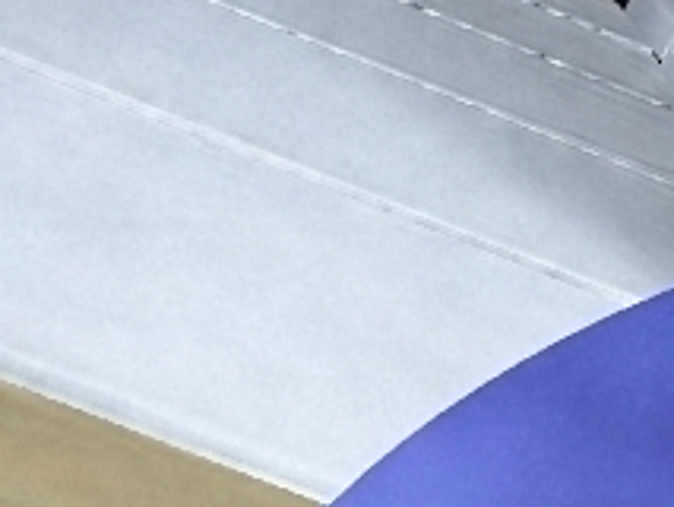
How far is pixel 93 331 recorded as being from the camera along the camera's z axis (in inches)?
8.77

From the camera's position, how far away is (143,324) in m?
0.232

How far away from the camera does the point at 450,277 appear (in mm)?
313

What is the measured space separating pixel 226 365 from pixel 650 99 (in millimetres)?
423

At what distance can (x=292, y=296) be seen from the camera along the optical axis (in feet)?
0.878

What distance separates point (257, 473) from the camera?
20.4 centimetres

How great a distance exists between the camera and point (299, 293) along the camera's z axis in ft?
0.887

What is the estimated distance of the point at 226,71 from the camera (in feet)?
1.302

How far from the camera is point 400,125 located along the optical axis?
41.6cm

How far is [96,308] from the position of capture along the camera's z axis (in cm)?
23.1

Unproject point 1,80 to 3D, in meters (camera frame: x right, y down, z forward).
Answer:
(-0.066, -0.034, 0.318)

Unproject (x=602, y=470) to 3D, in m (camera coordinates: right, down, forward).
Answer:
(0.010, 0.008, 0.062)

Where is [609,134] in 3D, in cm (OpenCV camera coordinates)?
(8.5, -3.7, 51.9)
